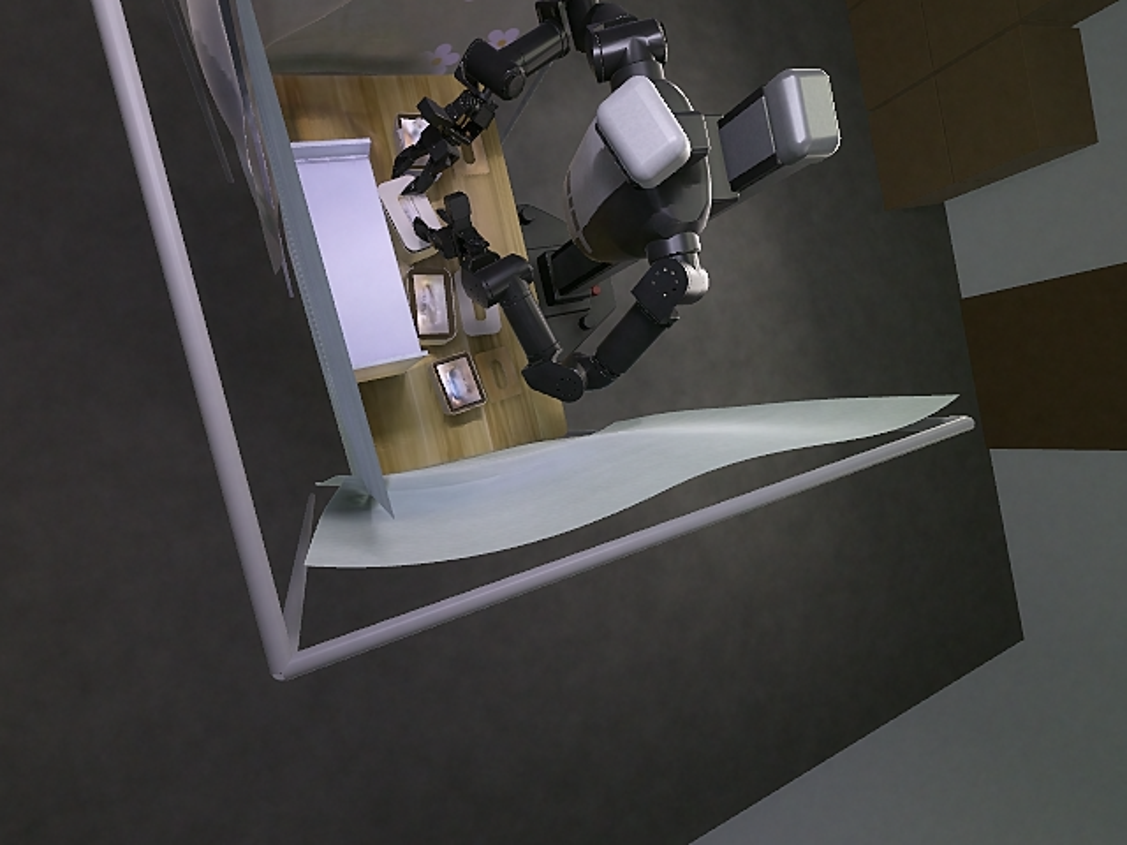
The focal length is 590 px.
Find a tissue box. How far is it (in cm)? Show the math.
Pixel: (453, 393)
Edge pixels: (447, 357), (466, 410)
Size in the image = √((466 − 447)² + (410 − 357)²) = 56 px
True size ≈ 14.5 cm
Distance from the camera = focal length × true size / size in the image = 590 × 14.5 / 56 = 152.8 cm
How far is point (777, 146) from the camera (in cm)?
105.5
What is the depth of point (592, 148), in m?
1.151
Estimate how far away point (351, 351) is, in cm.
111.9
